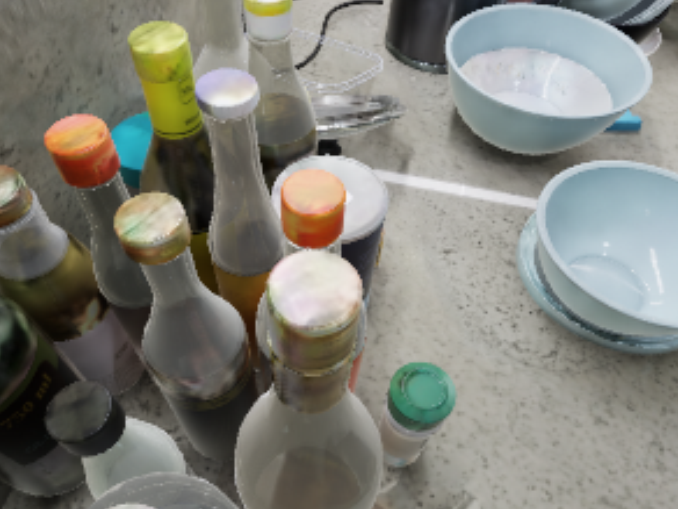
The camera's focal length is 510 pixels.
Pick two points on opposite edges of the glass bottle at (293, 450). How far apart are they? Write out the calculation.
True size ~ 7.7 cm
Opposite edges: (237, 438), (383, 470)
Size in pixels = sqrt((383 - 237)**2 + (470 - 438)**2) = 149 px
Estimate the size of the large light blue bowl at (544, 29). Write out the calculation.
True size ~ 20.9 cm
Opposite edges: (448, 80), (651, 80)
Size in pixels = 651 - 448 = 203 px
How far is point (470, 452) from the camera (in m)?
0.407
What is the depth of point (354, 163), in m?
0.393
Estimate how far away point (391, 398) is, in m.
0.313
